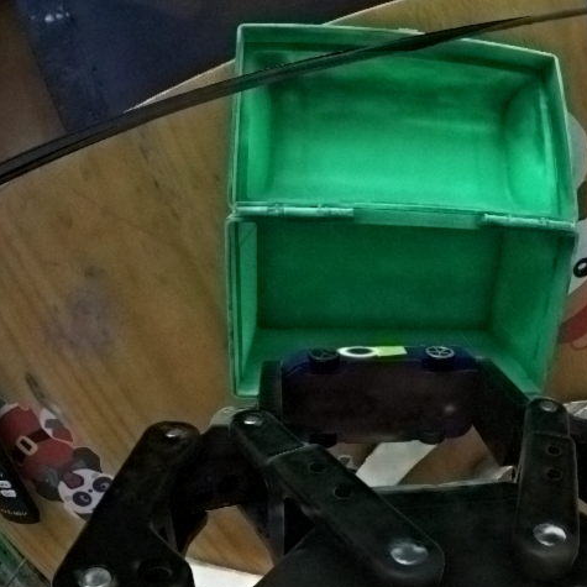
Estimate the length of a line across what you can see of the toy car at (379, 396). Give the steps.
Physical span: about 3.3 cm
Endpoints: (378, 346), (381, 442)
Span in the image = sqrt((381 - 378)^2 + (442 - 346)^2) = 96 px
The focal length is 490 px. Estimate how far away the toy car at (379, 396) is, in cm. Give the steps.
Depth = focal length * physical span / span in the image = 490 * 3.3 / 96 = 16.8 cm
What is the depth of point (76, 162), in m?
0.218
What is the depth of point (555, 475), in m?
0.085
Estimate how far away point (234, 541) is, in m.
0.325
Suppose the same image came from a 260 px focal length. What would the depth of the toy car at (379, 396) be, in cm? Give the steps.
Depth = focal length * physical span / span in the image = 260 * 3.3 / 96 = 8.9 cm
